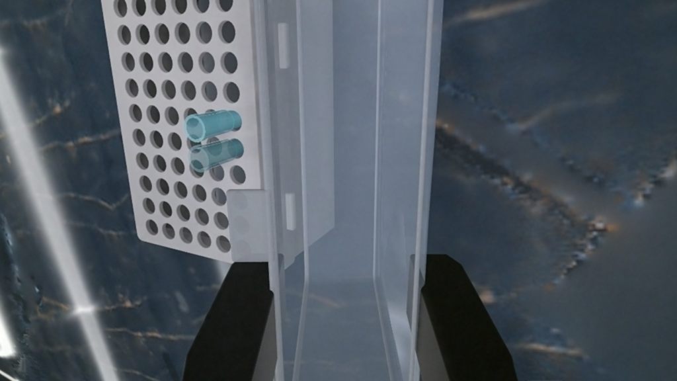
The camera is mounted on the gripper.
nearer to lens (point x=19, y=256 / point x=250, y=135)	point x=250, y=135
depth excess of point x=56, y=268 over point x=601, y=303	174 mm
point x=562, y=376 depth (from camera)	200 mm
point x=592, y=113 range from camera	167 mm
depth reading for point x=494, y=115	182 mm
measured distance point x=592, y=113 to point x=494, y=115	35 mm
